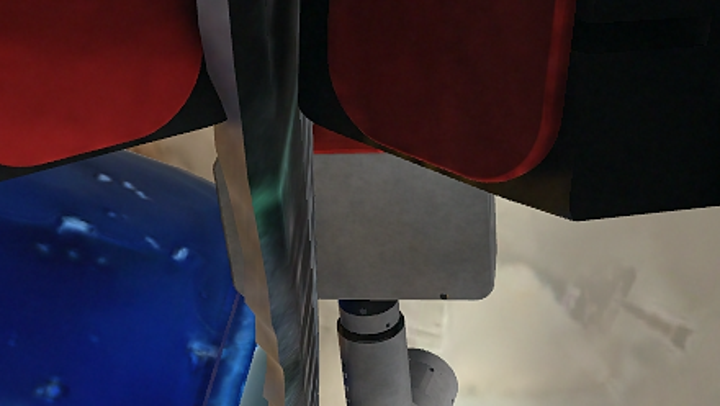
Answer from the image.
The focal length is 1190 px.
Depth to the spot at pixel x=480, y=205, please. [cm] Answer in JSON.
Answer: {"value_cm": 74.8}
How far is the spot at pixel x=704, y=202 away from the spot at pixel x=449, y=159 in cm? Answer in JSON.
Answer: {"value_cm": 2.6}
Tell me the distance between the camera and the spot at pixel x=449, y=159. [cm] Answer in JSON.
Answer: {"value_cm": 12.4}
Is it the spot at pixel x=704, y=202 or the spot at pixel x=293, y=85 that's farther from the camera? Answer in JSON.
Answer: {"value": "spot at pixel x=293, y=85"}
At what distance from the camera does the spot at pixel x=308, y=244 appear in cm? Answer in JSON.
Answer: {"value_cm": 22.0}
